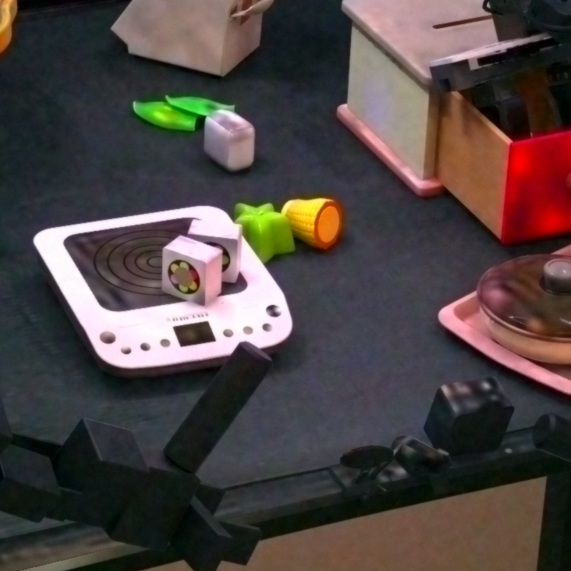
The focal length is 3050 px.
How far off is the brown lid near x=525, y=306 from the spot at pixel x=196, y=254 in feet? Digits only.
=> 0.8
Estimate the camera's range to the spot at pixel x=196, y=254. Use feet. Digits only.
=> 7.2
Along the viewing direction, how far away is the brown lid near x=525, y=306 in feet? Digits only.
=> 7.2
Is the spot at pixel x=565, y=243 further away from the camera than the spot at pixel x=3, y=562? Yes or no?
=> yes
